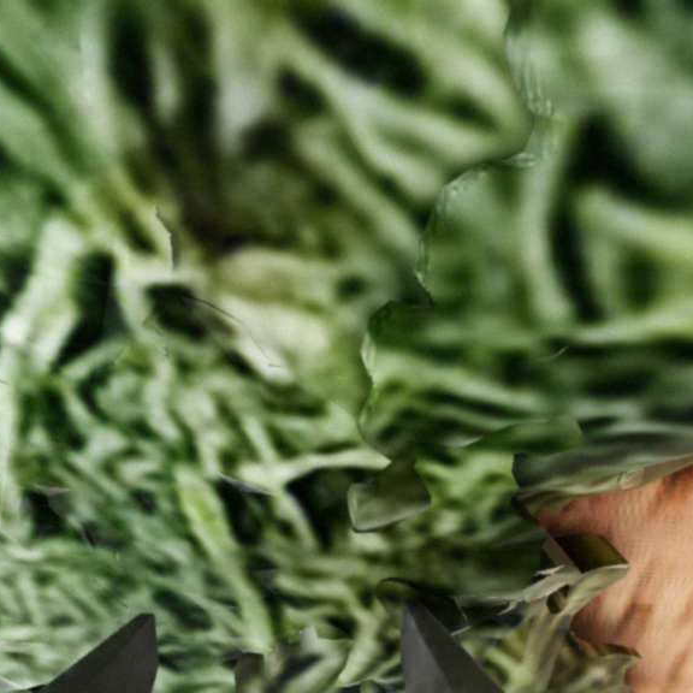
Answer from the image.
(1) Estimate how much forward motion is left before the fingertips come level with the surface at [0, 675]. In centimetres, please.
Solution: Roughly 1.1 centimetres.
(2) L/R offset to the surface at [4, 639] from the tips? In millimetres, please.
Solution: It comes to 67 millimetres left.
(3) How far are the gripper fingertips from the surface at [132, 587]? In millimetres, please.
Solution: My estimate: 36 millimetres.
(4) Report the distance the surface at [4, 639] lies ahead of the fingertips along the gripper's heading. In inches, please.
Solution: Around 0.3 inches forward.
